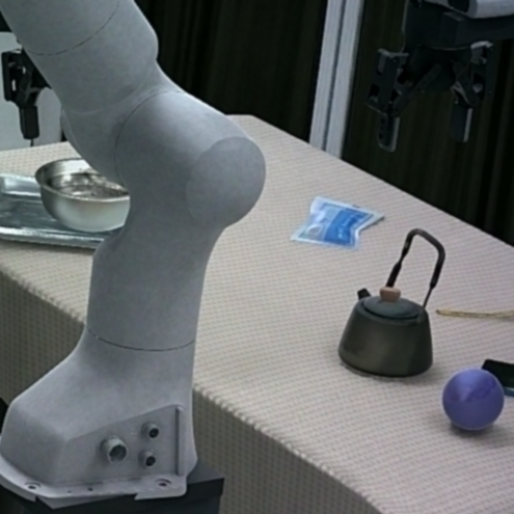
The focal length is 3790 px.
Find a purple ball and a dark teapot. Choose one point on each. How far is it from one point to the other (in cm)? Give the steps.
Purple ball: pixel (474, 394), depth: about 393.0 cm
Dark teapot: pixel (376, 334), depth: about 406.4 cm
Offset in the image plane: about 10.7 cm
Depth offset = 406.4 - 393.0 = 13.4 cm
Distance = sqrt(offset in the image plane^2 + depth offset^2) = sqrt(10.7^2 + 13.4^2) = 17.1 cm
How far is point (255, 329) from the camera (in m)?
4.17
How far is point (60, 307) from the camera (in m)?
4.19
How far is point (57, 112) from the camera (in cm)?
532.0
